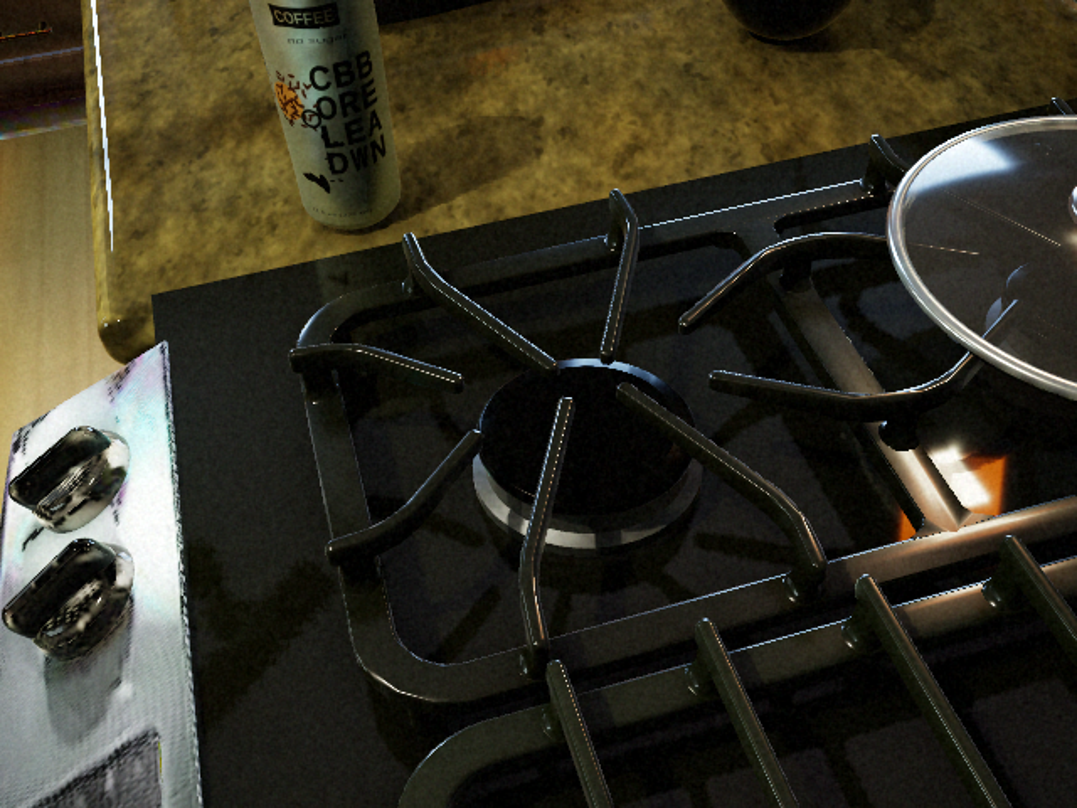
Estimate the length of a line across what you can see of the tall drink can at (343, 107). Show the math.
Real size ≈ 5.5 cm
Opposite edges: (279, 118), (388, 100)
Size in the image = √((388 - 279)² + (118 - 100)²) = 110 px
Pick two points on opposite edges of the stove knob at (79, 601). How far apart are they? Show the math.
Real size ≈ 3.7 cm
Opposite edges: (45, 567), (109, 631)
Size in the image = √((109 - 45)² + (631 - 567)²) = 91 px
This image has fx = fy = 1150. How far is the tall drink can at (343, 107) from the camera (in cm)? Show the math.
Depth = focal length × real size / size in the image = 1150 × 5.5 / 110 = 57.5 cm
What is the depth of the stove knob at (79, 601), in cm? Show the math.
Depth = focal length × real size / size in the image = 1150 × 3.7 / 91 = 46.8 cm
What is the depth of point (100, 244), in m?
0.63
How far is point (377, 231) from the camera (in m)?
0.62
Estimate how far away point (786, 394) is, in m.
0.45
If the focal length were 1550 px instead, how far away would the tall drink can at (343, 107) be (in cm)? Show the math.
Depth = focal length × real size / size in the image = 1550 × 5.5 / 110 = 77.5 cm
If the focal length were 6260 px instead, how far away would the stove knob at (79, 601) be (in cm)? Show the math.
Depth = focal length × real size / size in the image = 6260 × 3.7 / 91 = 254.5 cm
